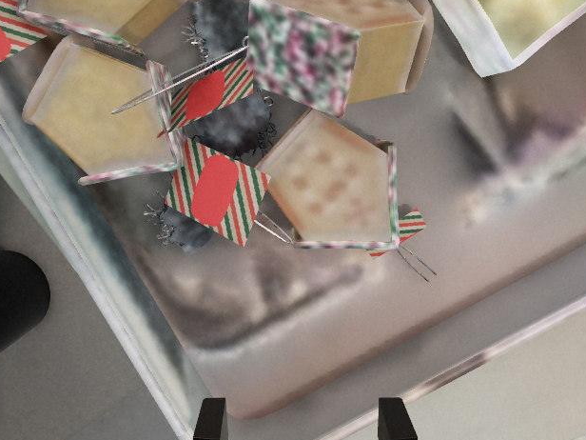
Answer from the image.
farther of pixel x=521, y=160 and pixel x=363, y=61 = pixel x=521, y=160
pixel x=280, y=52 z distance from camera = 10.0 inches
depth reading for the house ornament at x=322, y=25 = 9.3 inches
